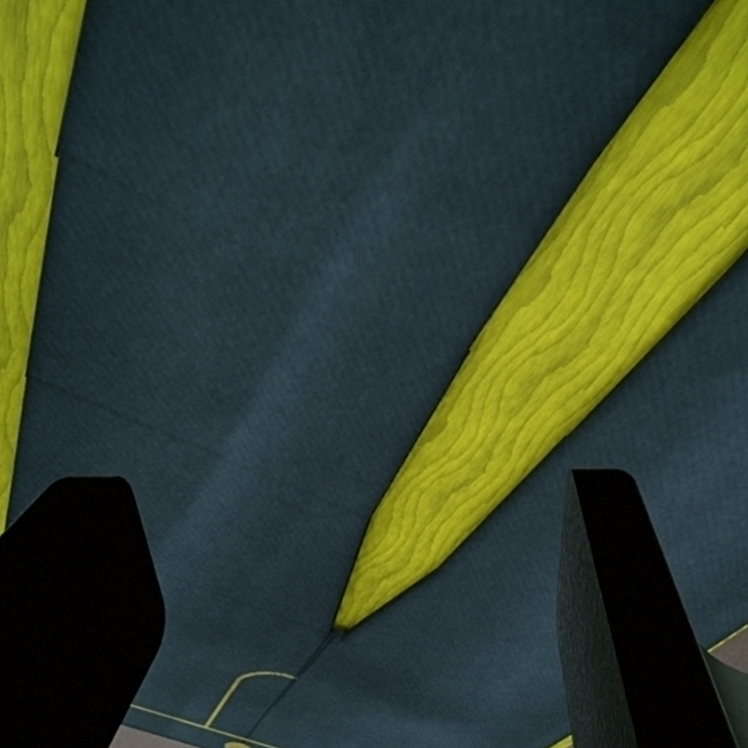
Input: would 9 cm of forward travel leave the gripper short of the spot at column 613, row 26
Reply YES or NO.
Output: YES.
Input: would 7 cm of forward travel leave the gripper short of the spot at column 686, row 367
Reply YES or NO.
Output: YES.
Input: From the wrist camera view, is the spot at column 613, row 26 on the gripper's left side? Reply YES or NO.
Output: NO.
Input: Based on this wrist cam shot, is the spot at column 686, row 367 left of where the TCP is now? Reply YES or NO.
Output: NO.
Input: wrist cam: the spot at column 613, row 26 above or below the jaws' center line, how far
(in cm)
Output: Target offset 4.9 cm up.
